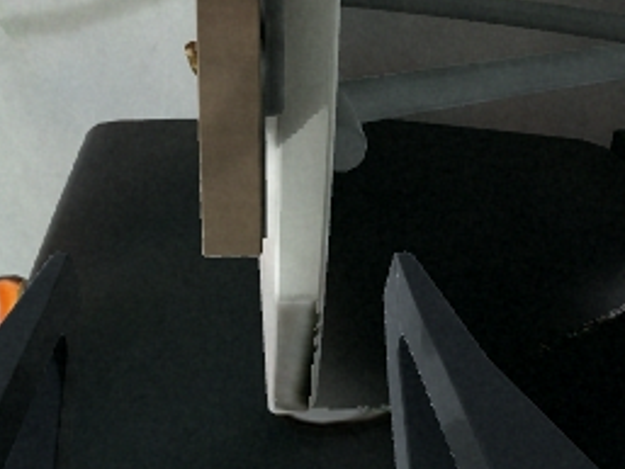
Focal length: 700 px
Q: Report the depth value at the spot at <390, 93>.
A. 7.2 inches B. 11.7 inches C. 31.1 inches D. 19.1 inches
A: B. 11.7 inches
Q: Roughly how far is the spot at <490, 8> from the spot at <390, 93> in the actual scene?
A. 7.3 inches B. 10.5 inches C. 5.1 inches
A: A. 7.3 inches
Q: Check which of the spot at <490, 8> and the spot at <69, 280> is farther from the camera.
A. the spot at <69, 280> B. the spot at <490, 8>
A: B. the spot at <490, 8>
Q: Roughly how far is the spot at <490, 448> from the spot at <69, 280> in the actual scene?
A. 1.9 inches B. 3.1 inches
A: B. 3.1 inches
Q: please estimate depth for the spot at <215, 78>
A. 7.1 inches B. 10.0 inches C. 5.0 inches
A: C. 5.0 inches
